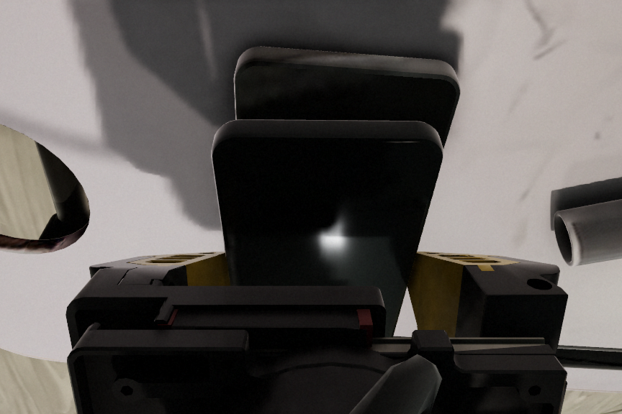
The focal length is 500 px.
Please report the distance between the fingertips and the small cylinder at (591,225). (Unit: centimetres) 11.5
